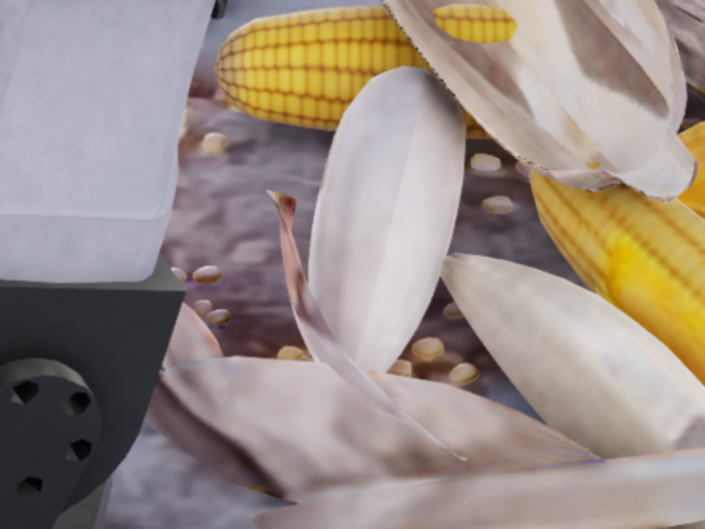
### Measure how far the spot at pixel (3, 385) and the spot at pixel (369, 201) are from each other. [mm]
They're about 255 millimeters apart.

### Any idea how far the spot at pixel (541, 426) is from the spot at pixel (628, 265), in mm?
roughly 106 millimeters

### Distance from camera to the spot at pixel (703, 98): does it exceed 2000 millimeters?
No

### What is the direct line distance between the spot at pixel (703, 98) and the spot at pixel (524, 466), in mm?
approx 245 millimeters

